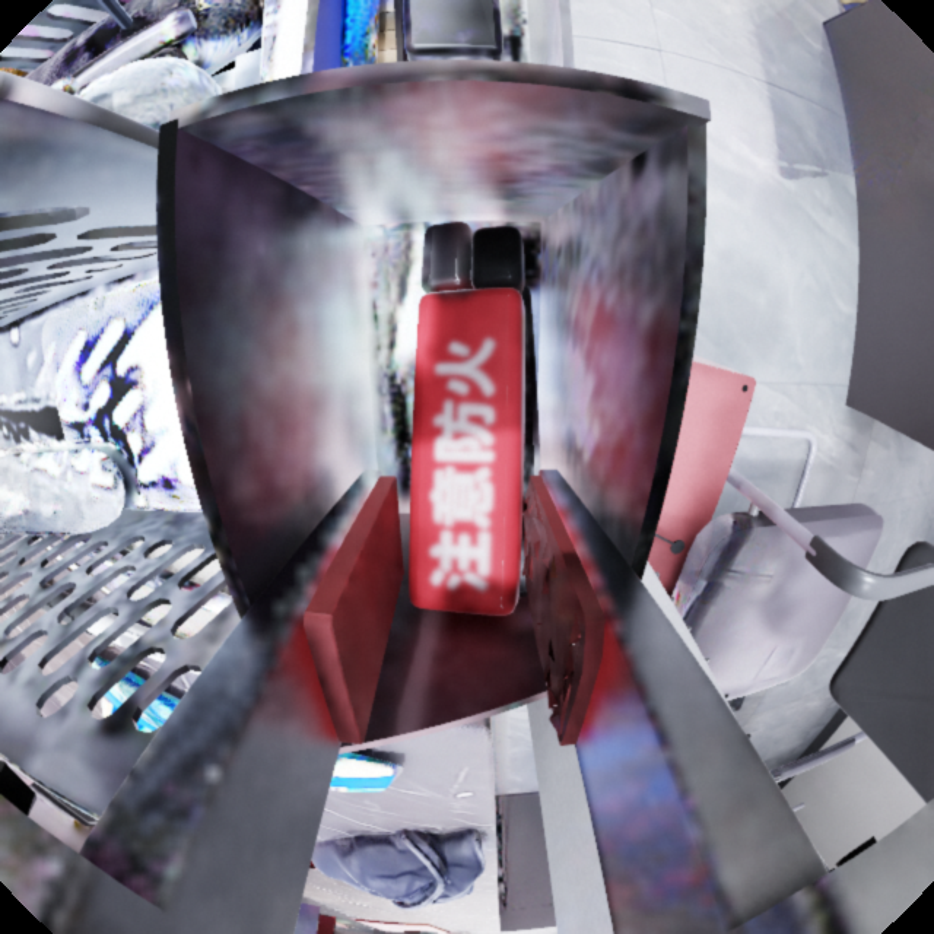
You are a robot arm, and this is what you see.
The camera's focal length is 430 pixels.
**Question:** For alignment with the spot at x=165, y=607, would you move the gripper left or right? Answer in a sentence.
**Answer:** Measured against the claw, the spot at x=165, y=607 lies left.

**Question:** For alignment with the spot at x=492, y=857, would you move the gripper left or right? Answer in a sentence.
**Answer:** Measured against the claw, the spot at x=492, y=857 lies right.

**Question:** For alignment with the spot at x=486, y=839, would you move the gripper left or right? Answer in a sentence.
**Answer:** Measured against the claw, the spot at x=486, y=839 lies right.

**Question:** What is the vertical displacement of the spot at x=165, y=607 from the gripper axis in the end effector's frame? Roughly is fine. Answer in a sentence.
**Answer:** In the wrist camera image, the vertical offset of the spot at x=165, y=607 from the gripper's pointing line is 0.06 m down.

**Question:** How far is it, along the gripper's heading, from the fingertips to the spot at x=486, y=839? Roughly is fine. Answer in a sentence.
**Answer:** To be level with the spot at x=486, y=839, the gripper must still advance 0.07 m.

